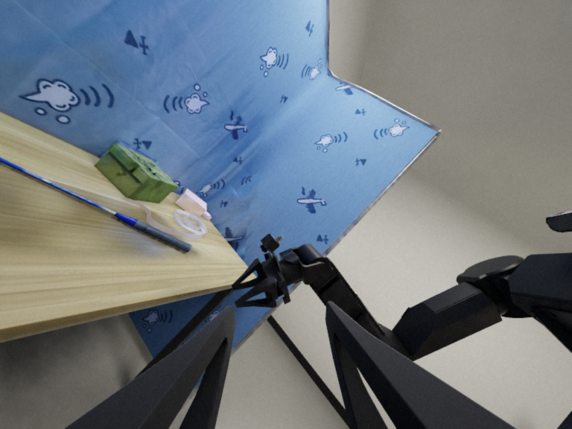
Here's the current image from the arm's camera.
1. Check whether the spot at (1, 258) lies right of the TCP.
Nope
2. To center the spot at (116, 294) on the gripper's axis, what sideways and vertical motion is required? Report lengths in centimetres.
left by 27.8; down by 13.1
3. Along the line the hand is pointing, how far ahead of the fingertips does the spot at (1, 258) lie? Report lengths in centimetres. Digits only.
13.6
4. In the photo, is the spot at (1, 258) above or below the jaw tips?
Above
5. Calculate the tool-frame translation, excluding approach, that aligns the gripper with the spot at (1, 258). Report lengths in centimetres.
left by 35.7; down by 3.4
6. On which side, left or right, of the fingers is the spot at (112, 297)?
left
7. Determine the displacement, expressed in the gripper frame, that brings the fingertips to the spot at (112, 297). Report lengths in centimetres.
left by 27.7; down by 12.9; forward by 17.3
